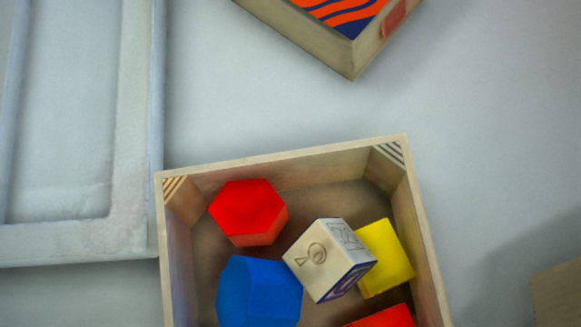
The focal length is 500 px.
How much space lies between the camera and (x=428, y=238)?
0.778ft

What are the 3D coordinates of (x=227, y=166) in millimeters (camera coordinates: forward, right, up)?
(253, -32, -2)

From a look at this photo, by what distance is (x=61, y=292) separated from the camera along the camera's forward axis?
0.978ft

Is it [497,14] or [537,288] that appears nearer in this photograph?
[537,288]

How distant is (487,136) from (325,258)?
14.8 cm

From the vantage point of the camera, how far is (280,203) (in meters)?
0.265

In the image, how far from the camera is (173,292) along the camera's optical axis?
0.239 metres

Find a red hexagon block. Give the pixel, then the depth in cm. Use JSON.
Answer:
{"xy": [241, 203], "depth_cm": 26.6}

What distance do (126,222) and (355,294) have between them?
0.137 meters

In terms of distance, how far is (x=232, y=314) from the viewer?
240mm

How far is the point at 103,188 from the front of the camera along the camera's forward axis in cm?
30.5

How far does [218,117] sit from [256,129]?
1.07 inches

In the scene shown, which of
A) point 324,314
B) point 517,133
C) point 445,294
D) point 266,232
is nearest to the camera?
point 445,294

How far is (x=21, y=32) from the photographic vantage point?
334mm

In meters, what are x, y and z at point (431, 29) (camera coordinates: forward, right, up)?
(0.343, 0.097, 0.092)

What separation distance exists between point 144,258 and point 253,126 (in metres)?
0.107

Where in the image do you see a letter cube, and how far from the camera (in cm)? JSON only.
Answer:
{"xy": [329, 274], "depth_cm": 23.8}

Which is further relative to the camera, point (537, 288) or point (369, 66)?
point (369, 66)

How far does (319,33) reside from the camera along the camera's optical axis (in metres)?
0.309
